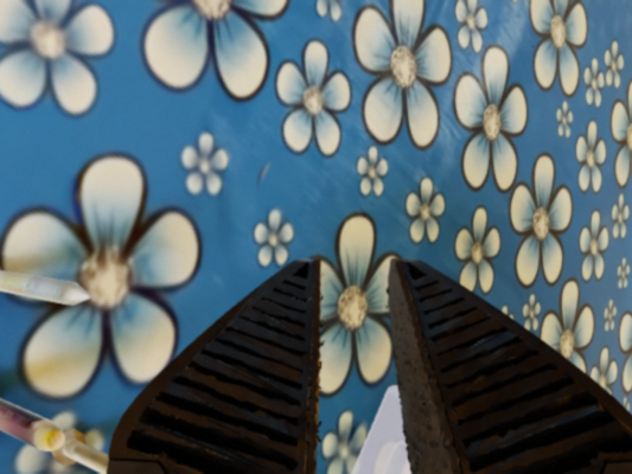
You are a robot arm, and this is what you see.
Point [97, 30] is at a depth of 196 millimeters.
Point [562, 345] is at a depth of 392 millimeters.
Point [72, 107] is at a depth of 192 millimeters.
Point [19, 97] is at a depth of 182 millimeters.
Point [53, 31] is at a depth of 187 millimeters.
